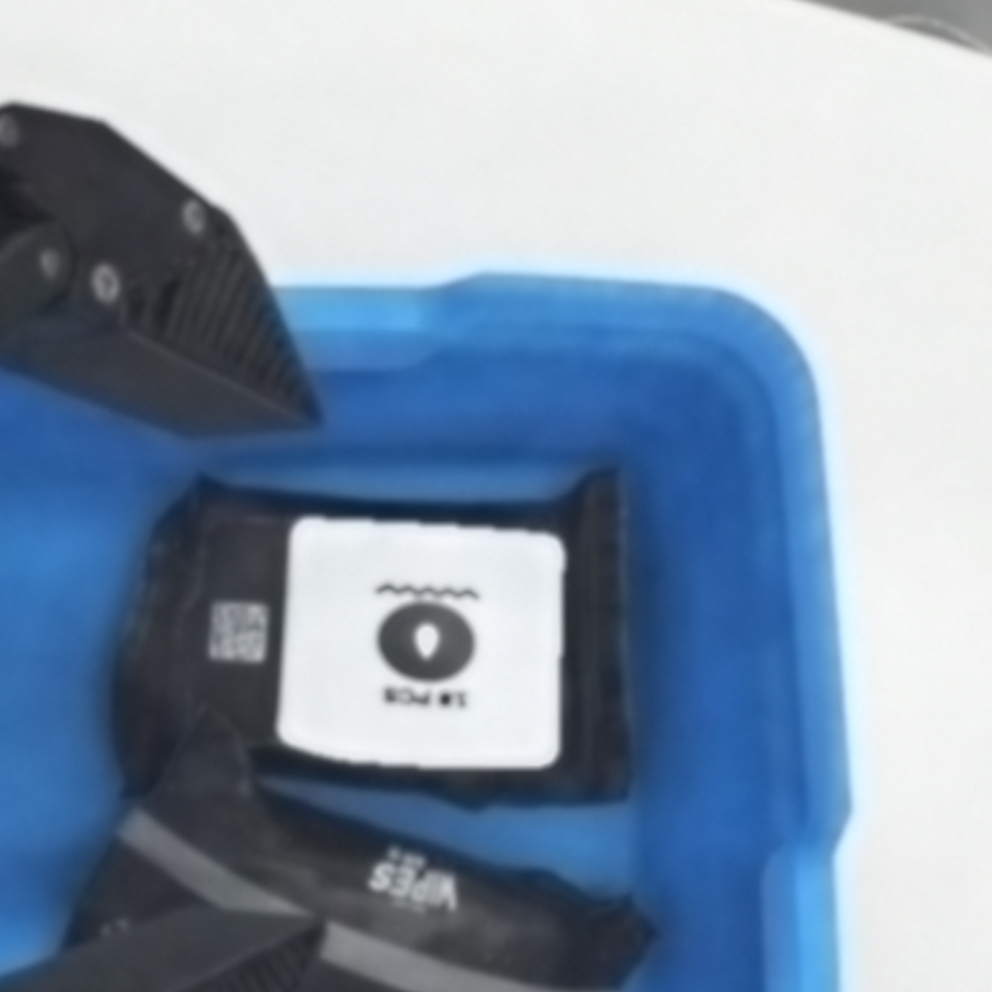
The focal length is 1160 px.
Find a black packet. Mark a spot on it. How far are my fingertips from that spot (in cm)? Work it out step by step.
Where the fingertips would meet: pixel (284, 673), depth ≈ 19.5 cm
Black packet: pixel (420, 600), depth ≈ 26.0 cm
Forward = object depth - fingertip depth = 26.0 - 19.5 = 6.5 cm
Right of the fingertips ≈ 1.1 cm
Down from the fingertips ≈ -1.1 cm
Straight-line distance = √(forward² + right² + down²) = √(6.5² + 1.1² + (-1.1)²) = 6.7 cm
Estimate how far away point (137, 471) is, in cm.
27.4
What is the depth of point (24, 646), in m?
0.264
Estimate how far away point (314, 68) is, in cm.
30.1
